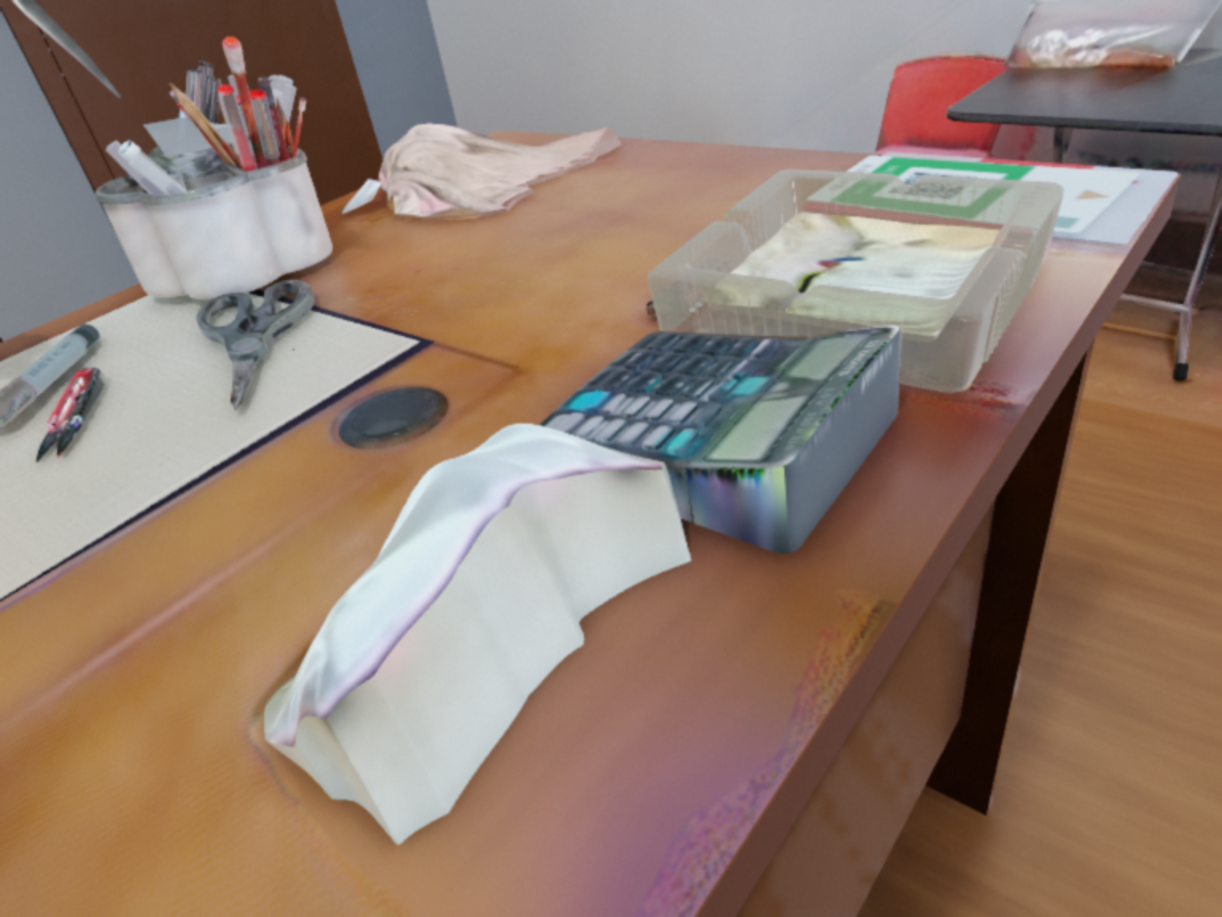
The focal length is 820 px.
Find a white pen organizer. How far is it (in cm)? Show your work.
Pixel: (244, 225)
Edges: (121, 244), (313, 186)
Apparent size = √((313 − 121)² + (244 − 186)²) = 201 px
Actual size ≈ 15.0 cm
Depth = focal length × actual size ÷ apparent size = 820 × 15.0 ÷ 201 = 61.2 cm
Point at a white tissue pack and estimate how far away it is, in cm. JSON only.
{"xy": [408, 661], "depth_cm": 25.9}
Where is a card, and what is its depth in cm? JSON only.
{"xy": [1128, 210], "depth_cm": 53.5}
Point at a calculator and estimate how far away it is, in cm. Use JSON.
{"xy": [750, 438], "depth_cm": 33.5}
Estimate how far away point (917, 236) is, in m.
0.51
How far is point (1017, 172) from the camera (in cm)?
61.0
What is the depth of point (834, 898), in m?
0.68
